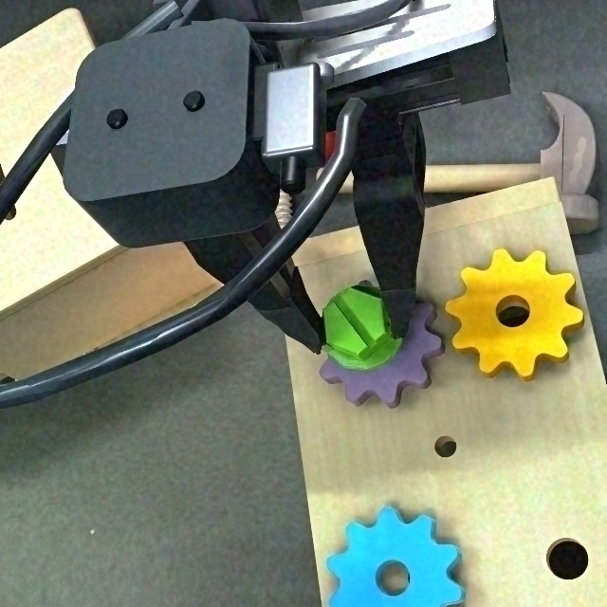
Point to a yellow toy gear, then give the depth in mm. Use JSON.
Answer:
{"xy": [495, 356], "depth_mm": 420}

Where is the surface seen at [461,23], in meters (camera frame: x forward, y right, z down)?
(0.311, 0.046, -0.082)

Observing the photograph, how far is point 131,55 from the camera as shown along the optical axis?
265mm

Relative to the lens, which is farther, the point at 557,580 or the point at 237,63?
the point at 557,580

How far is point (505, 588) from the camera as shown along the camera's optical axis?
1.315ft

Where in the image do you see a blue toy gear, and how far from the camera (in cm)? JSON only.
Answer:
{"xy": [411, 542], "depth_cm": 40.7}

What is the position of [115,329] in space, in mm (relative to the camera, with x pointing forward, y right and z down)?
(612, -109, 15)

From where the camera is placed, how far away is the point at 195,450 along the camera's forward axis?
0.59m

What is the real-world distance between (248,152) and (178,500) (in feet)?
1.24

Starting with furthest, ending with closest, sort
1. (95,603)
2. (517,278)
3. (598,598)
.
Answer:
(95,603), (517,278), (598,598)

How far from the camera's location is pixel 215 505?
581mm

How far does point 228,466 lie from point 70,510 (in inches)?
3.85

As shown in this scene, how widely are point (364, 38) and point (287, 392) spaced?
0.972 ft

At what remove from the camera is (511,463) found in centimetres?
41.4

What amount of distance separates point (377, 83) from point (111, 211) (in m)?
0.12

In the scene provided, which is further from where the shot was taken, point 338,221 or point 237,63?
point 338,221

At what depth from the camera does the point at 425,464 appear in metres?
0.42

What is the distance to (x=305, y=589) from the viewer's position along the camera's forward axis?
1.813 feet

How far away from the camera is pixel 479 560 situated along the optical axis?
1.334 ft
